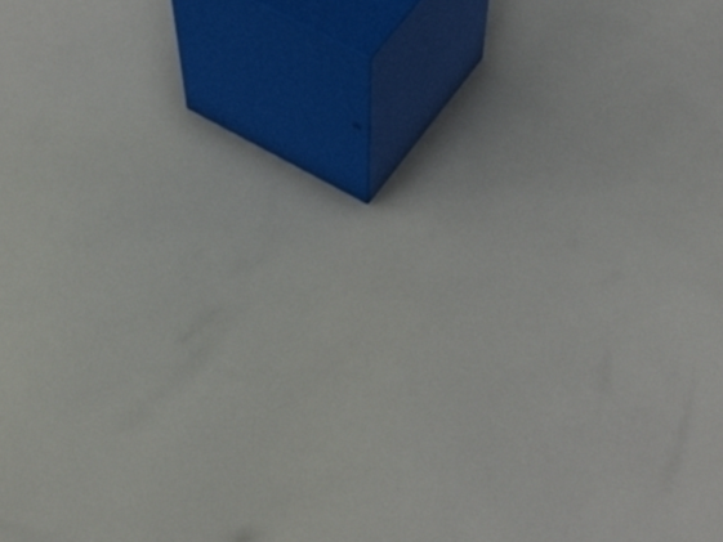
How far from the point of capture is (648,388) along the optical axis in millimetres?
319

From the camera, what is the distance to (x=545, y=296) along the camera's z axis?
330mm

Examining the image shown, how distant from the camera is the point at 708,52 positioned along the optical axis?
36.5cm

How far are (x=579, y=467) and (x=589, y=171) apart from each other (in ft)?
0.233

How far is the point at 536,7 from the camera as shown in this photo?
37.2 centimetres

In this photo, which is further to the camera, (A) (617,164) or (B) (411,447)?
(A) (617,164)

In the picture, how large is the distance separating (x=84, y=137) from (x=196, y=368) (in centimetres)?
6.5

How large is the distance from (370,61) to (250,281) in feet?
0.189

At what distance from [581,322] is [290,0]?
0.290 feet

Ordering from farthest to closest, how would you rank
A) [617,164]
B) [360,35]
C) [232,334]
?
[617,164], [232,334], [360,35]

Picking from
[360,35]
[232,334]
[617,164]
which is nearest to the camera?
[360,35]

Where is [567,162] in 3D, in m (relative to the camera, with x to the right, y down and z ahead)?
(0.045, -0.024, 0.348)

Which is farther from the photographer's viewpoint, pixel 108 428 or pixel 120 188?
pixel 120 188

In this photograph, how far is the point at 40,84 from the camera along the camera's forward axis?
359mm

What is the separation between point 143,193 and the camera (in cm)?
34.3

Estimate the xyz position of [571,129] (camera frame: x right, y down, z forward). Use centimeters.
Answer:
(4.6, -3.1, 35.3)

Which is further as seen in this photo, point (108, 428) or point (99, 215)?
point (99, 215)

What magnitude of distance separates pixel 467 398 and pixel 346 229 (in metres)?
0.047

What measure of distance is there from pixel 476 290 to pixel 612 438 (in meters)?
0.042

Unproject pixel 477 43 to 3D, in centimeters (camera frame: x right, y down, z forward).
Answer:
(2.6, -5.1, 35.4)

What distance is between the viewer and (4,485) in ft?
1.004

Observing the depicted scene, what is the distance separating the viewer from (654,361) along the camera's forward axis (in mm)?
322

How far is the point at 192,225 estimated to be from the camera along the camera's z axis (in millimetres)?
339
